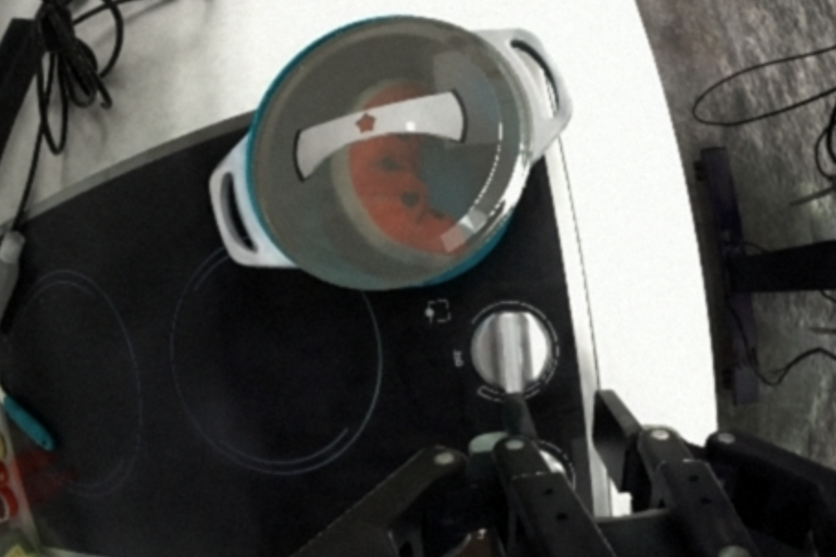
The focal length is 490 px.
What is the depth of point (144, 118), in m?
0.271
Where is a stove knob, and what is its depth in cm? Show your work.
Pixel: (511, 335)
Endpoints: (483, 322), (540, 378)
Apparent span = √((540 − 483)² + (378 − 322)²) = 80 px
Real span ≈ 4.1 cm
Distance = focal length × real span / apparent span = 490 × 4.1 / 80 = 25.1 cm
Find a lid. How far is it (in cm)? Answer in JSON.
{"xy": [416, 120], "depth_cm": 15.4}
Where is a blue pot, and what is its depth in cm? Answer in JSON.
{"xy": [250, 217], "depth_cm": 17.9}
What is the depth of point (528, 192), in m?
0.248
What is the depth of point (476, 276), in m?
0.253
